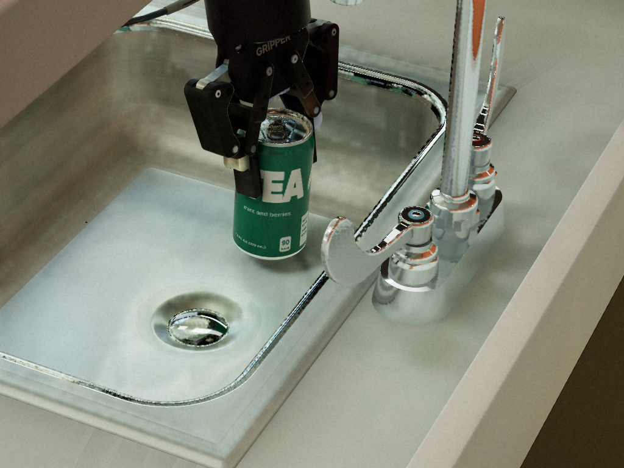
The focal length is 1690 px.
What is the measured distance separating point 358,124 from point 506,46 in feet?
0.452

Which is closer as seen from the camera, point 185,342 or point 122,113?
point 185,342

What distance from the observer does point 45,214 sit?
1.319 metres

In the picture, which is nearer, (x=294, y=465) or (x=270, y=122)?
(x=294, y=465)

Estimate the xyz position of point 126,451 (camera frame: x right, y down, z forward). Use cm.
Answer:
(-10.5, 12.3, 95.1)

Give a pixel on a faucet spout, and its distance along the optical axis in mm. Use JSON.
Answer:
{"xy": [458, 114], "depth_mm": 1036}

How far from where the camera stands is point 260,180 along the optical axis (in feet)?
4.035

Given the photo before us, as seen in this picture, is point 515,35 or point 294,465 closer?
point 294,465

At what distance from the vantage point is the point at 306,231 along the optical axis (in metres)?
1.280

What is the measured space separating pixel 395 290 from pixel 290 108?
0.855 ft

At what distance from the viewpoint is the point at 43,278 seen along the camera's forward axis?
1.269m

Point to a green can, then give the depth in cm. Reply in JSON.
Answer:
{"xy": [282, 164], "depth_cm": 122.4}

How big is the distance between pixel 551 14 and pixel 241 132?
0.323m

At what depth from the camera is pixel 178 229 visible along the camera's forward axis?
4.354 feet

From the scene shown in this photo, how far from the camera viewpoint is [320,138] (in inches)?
53.56

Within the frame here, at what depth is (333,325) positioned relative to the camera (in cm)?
104.8

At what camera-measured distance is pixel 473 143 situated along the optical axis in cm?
110.9

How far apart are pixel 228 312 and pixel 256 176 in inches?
4.17

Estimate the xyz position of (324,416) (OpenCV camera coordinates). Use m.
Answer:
(0.007, 0.106, 0.981)
